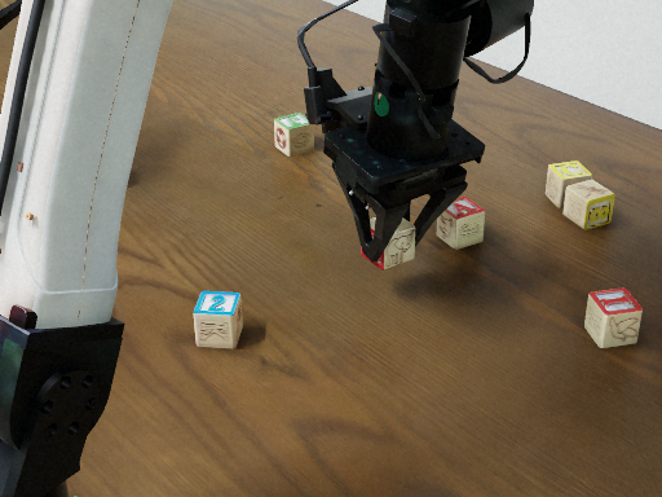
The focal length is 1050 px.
In this image, the depth of the spot at pixel (x=378, y=159) is roughly 28.7 inches.
Seen from the camera, the letter block near (x=466, y=212) lies at a depth of 34.7 inches.
The camera's distance to the spot at pixel (x=135, y=291) comes out to 32.9 inches.
